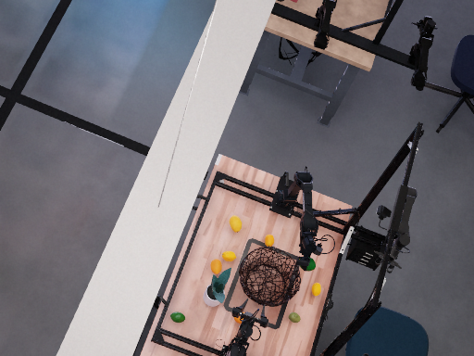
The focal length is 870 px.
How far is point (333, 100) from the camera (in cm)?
574.5
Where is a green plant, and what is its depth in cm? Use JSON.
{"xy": [217, 292], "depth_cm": 425.5}
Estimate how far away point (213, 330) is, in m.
4.235
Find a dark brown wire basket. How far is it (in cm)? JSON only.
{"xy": [241, 280], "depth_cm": 426.9}
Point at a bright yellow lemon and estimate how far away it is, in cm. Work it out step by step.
Location: (235, 225)
Edges: (231, 216), (239, 231)
Span in the image = sqrt((239 - 231)^2 + (231 - 216)^2) = 17 px
Real span: about 9.1 cm
Distance from the camera = focal length * real span / span in the image = 870 * 9.1 / 17 = 465.7 cm
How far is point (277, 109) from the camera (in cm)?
597.8
